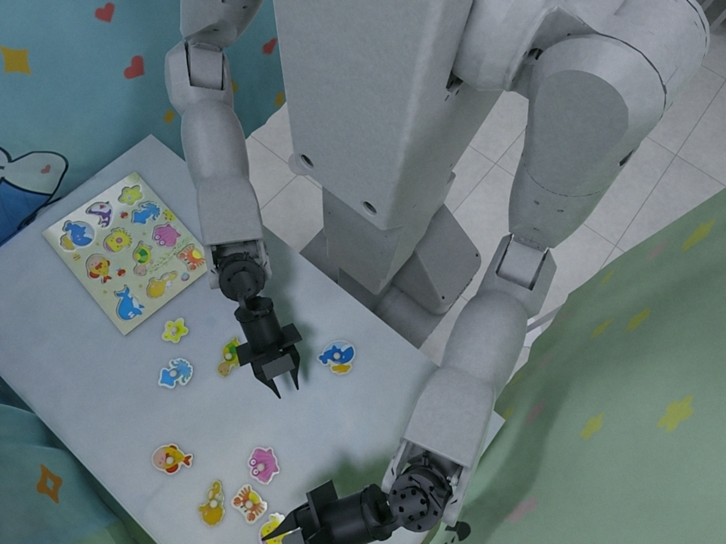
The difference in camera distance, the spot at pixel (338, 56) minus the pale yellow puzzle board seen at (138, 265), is -19 inches.
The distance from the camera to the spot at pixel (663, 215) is 76 inches.
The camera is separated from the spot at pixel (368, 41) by 16 inches.
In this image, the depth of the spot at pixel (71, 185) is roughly 40 inches.
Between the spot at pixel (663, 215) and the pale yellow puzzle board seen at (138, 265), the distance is 80 inches.
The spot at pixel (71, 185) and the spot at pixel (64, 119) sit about 7 inches from each other.
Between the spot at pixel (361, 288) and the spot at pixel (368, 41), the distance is 34 inches.
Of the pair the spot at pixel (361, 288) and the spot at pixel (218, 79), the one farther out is the spot at pixel (361, 288).
